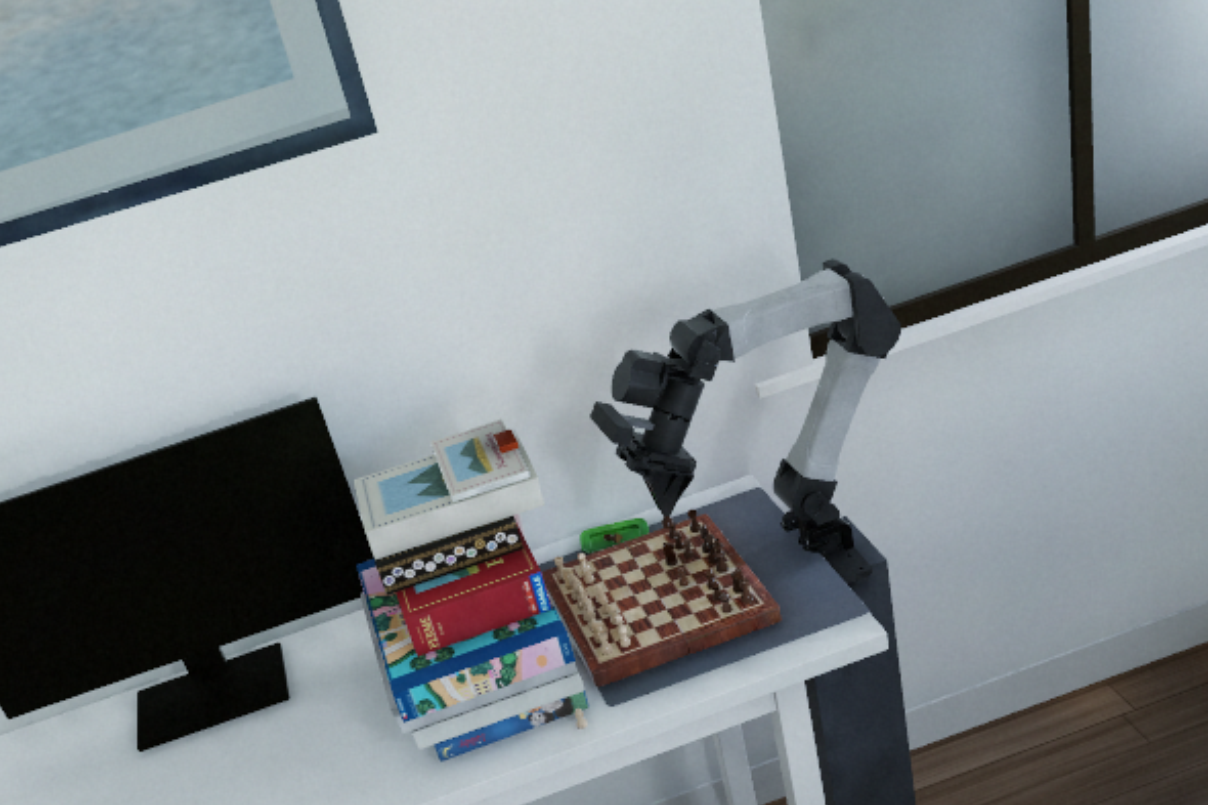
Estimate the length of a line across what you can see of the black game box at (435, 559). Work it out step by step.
Real size ~ 19.2 cm
Opposite edges: (381, 577), (517, 532)
Size in the image = sqrt((517 - 381)**2 + (577 - 532)**2) = 143 px
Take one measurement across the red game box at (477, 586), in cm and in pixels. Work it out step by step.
Real size ~ 19.1 cm
Opposite edges: (401, 613), (538, 565)
Size in the image = sqrt((538 - 401)**2 + (613 - 565)**2) = 145 px
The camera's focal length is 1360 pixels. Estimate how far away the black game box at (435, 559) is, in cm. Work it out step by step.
Depth = focal length * real size / size in the image = 1360 * 19.2 / 143 = 182.6 cm
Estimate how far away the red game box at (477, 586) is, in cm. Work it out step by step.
Depth = focal length * real size / size in the image = 1360 * 19.1 / 145 = 179.1 cm
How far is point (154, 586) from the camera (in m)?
2.058
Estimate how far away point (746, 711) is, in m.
1.911
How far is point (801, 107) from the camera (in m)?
2.044
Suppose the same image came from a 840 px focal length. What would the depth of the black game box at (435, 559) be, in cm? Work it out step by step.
Depth = focal length * real size / size in the image = 840 * 19.2 / 143 = 112.8 cm
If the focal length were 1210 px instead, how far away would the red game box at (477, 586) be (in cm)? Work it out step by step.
Depth = focal length * real size / size in the image = 1210 * 19.1 / 145 = 159.4 cm
